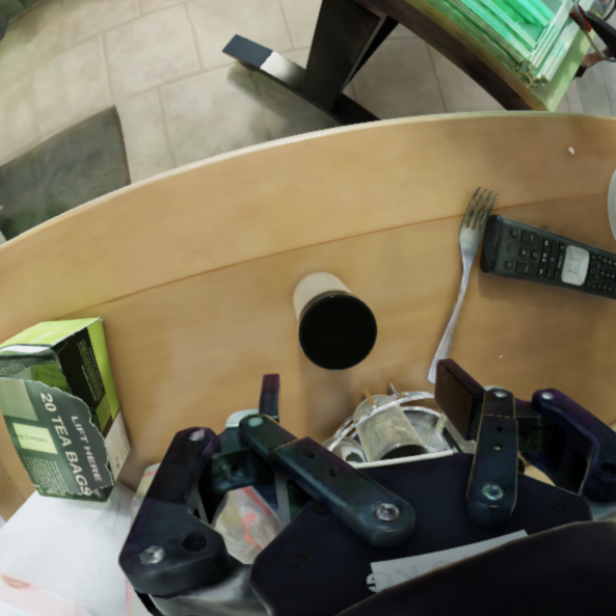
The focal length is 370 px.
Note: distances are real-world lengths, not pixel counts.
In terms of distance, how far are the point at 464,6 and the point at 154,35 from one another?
3.617 feet

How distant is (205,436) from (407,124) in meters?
0.27

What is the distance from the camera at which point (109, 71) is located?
0.95m

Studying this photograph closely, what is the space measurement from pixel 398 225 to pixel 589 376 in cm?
30.2

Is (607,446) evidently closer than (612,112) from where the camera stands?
Yes

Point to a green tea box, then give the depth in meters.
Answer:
(69, 364), 0.218 meters

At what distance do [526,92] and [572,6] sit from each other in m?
0.17

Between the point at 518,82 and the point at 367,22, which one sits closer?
the point at 518,82

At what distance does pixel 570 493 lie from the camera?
6.8 cm

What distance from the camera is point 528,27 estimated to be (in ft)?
0.99

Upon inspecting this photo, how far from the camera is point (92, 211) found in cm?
26.0

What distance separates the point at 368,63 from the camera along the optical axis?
1.03m

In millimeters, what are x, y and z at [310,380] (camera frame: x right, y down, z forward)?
(2, 62, 311)

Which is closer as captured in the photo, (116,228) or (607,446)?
(607,446)

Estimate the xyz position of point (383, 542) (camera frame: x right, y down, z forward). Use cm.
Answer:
(1.5, 4.7, 6.3)

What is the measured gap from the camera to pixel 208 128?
1.04 meters

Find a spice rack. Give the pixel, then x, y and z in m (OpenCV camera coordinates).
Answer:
(416, 413), at (0.100, 0.097, 0.321)

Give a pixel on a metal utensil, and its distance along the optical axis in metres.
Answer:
[473,241], 0.290 metres

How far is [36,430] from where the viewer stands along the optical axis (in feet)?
0.68

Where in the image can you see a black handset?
(608, 279)

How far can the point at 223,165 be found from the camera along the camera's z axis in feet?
0.86
